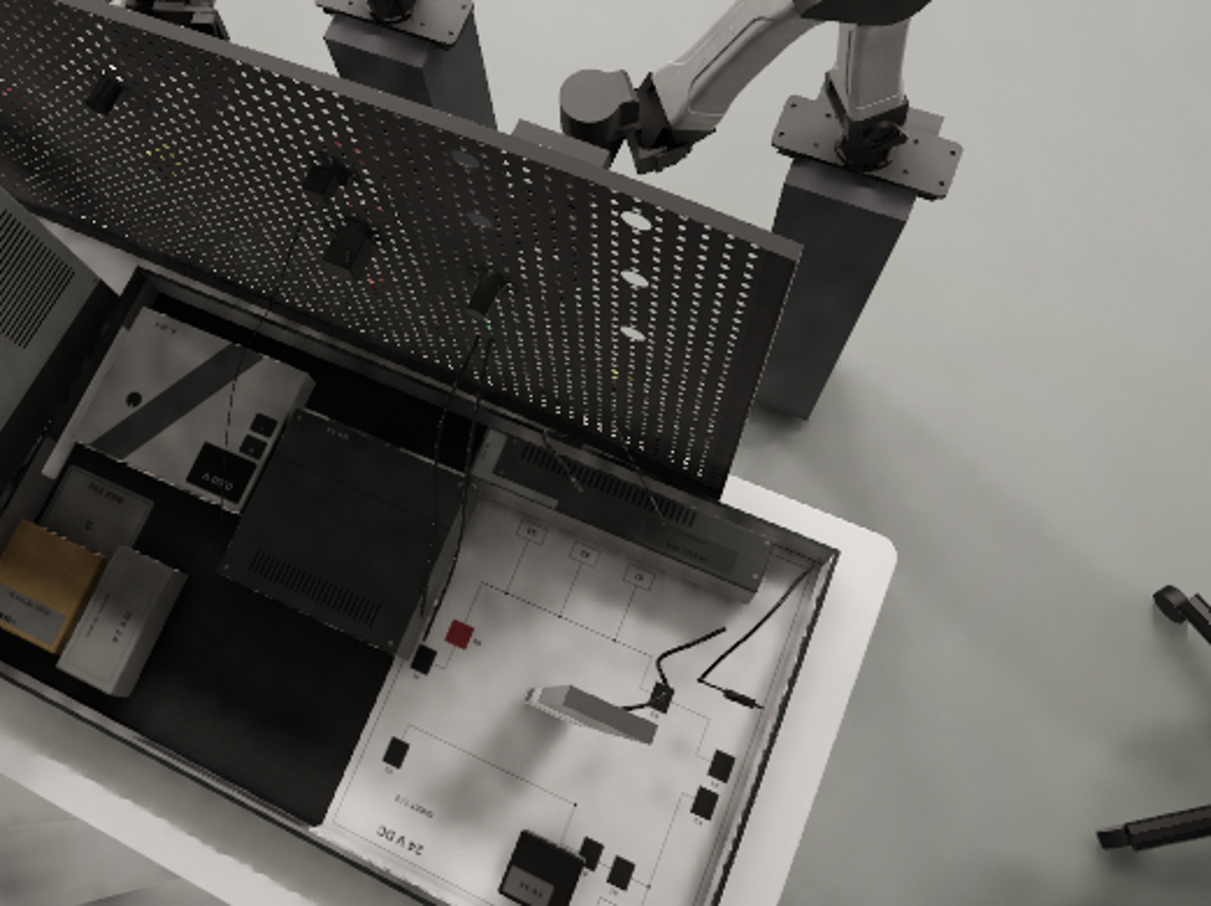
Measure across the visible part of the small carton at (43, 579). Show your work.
Real size ≈ 11.0 cm
Opposite edges: (16, 634), (64, 538)
Size in the image = √((64 − 16)² + (634 − 538)²) = 107 px
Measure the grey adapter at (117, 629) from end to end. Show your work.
Real size ≈ 13.8 cm
Opposite edges: (90, 684), (153, 560)
Size in the image = √((153 − 90)² + (684 − 560)²) = 139 px
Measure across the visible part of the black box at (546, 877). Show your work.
Real size ≈ 6.5 cm
Opposite edges: (509, 859), (573, 891)
Size in the image = √((573 − 509)² + (891 − 859)²) = 72 px
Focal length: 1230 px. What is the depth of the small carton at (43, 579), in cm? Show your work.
Depth = focal length × real size / size in the image = 1230 × 11.0 / 107 = 126.4 cm
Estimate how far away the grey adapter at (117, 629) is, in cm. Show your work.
Depth = focal length × real size / size in the image = 1230 × 13.8 / 139 = 122.1 cm
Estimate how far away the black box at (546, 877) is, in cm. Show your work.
Depth = focal length × real size / size in the image = 1230 × 6.5 / 72 = 111.0 cm
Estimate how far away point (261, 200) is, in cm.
113.4
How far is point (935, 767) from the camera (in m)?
1.923
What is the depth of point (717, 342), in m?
0.945
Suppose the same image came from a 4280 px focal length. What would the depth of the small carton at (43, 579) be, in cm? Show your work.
Depth = focal length × real size / size in the image = 4280 × 11.0 / 107 = 440.0 cm
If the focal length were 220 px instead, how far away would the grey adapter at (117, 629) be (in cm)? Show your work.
Depth = focal length × real size / size in the image = 220 × 13.8 / 139 = 21.8 cm
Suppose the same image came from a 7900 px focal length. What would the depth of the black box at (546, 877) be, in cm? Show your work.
Depth = focal length × real size / size in the image = 7900 × 6.5 / 72 = 713.2 cm
